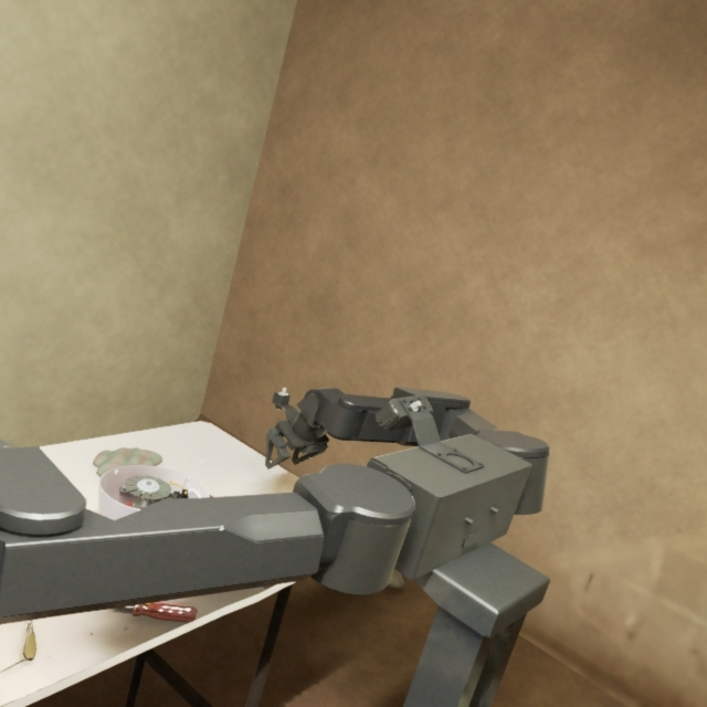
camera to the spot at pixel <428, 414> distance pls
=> The distance from the camera to the spot at pixel <428, 414> is 1.07 m.
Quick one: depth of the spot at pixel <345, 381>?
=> The camera is separated from the spot at pixel <345, 381> by 3.44 m.
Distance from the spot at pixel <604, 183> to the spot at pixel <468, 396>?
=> The distance of the spot at pixel <468, 396> from the spot at pixel <604, 183> is about 0.98 m.
